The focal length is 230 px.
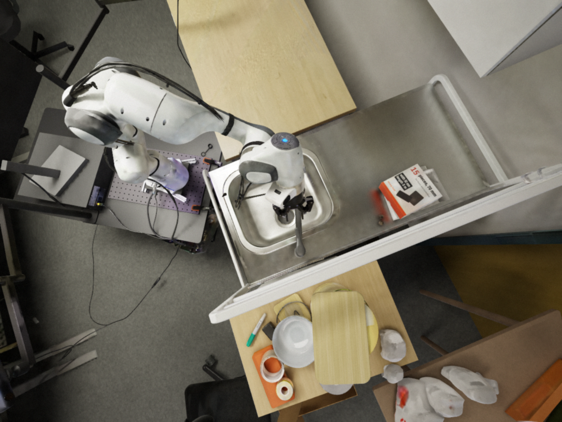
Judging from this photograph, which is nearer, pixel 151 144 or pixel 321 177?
pixel 321 177

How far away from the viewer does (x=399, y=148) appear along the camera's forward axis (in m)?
1.037

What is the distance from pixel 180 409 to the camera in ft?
5.815

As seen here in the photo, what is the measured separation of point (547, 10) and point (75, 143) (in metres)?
1.717

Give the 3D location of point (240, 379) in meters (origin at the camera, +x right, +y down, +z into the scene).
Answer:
(-0.238, 0.988, 1.375)

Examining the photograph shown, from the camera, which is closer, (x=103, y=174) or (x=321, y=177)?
(x=321, y=177)

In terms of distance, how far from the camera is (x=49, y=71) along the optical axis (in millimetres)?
931

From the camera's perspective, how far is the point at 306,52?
44.50 inches

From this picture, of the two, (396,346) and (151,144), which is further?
(151,144)

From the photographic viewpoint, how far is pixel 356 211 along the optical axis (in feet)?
3.299

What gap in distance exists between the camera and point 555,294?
1.054m

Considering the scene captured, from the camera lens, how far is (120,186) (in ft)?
4.081

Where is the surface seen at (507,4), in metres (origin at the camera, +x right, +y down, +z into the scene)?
(0.449, -0.409, 0.464)

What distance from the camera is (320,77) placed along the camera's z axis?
1106mm

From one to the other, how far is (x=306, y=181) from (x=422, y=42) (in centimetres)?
80.7

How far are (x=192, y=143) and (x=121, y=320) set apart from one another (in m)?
1.562

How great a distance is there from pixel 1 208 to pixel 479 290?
2.467 meters
